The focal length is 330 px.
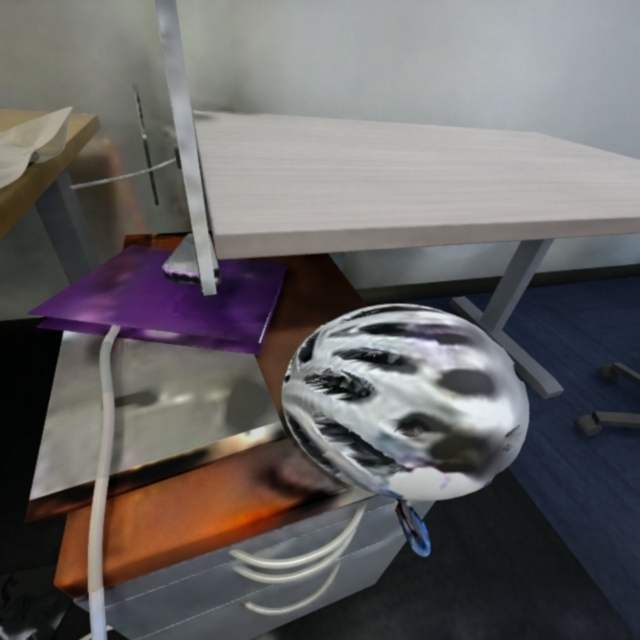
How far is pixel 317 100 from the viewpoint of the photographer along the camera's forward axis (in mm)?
952

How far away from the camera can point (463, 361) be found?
295mm

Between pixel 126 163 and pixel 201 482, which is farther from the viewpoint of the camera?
pixel 126 163

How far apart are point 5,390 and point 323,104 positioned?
1268mm

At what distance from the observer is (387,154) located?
25.45 inches

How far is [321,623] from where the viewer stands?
65.1 cm

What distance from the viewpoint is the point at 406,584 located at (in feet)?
2.343

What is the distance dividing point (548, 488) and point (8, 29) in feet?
5.595

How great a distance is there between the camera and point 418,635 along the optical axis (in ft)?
2.138

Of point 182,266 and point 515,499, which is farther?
point 515,499

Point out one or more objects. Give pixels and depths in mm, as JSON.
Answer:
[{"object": "white cable", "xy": [97, 536], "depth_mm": 242}, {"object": "white helmet", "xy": [429, 428], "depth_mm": 267}]

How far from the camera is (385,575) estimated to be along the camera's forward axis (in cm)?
72.3

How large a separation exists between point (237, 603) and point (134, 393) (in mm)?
305

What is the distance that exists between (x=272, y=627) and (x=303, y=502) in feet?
1.660

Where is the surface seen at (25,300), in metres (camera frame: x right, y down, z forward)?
(-0.947, -0.063, 1.060)

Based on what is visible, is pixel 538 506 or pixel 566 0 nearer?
pixel 538 506

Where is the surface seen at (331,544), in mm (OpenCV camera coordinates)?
(11, 214, 315)

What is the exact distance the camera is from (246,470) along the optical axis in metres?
0.310
